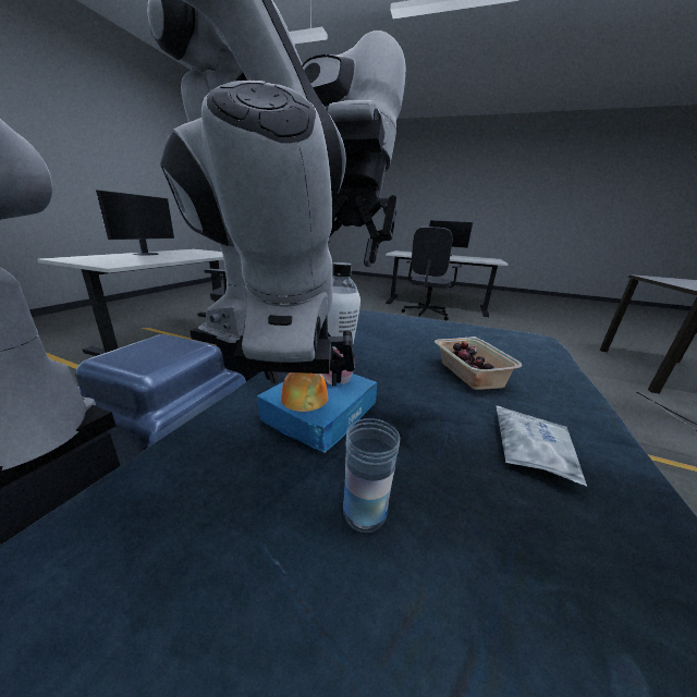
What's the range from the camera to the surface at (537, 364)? 78.4 centimetres
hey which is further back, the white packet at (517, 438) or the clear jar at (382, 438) The white packet
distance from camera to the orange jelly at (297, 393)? 43.7 centimetres
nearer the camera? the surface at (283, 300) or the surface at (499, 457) The surface at (283, 300)
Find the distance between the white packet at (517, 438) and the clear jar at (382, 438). 25.5 centimetres
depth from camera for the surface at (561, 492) 39.2 centimetres
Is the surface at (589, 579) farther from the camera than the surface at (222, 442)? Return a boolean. False
